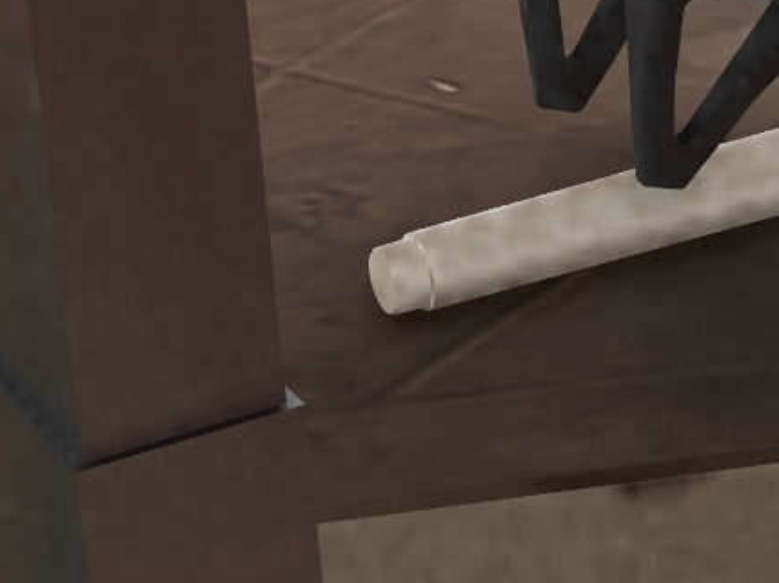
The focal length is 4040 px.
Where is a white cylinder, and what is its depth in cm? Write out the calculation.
Position in the image: (621, 231)
Edges: (606, 176), (628, 255)
Size in pixels = √((628 − 606)² + (255 − 176)²) = 82 px
Physical size ≈ 2.3 cm
Distance = focal length × physical size ÷ size in pixels = 4040 × 2.3 ÷ 82 = 113.3 cm
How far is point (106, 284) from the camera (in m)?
0.722
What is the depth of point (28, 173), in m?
0.721
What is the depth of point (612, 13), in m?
1.153
